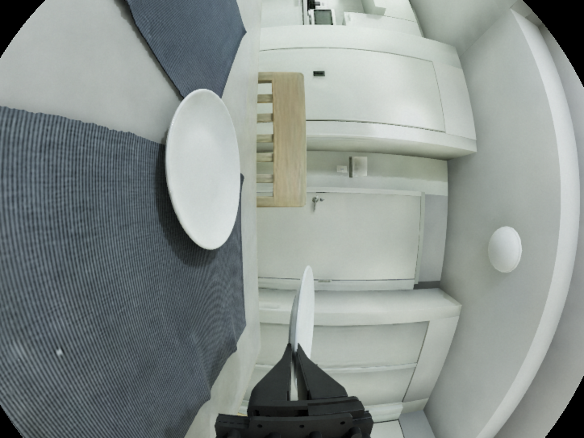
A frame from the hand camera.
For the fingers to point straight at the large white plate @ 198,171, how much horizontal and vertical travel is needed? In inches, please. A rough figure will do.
Move the gripper 4 inches left and 7 inches up.
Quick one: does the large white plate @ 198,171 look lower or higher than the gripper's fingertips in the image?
In the image, the large white plate @ 198,171 appears higher than the gripper's fingertips.
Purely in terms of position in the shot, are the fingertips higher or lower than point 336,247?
The fingertips are lower in the shot.
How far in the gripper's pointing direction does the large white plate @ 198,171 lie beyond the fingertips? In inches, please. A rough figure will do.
3 inches along the approach axis.
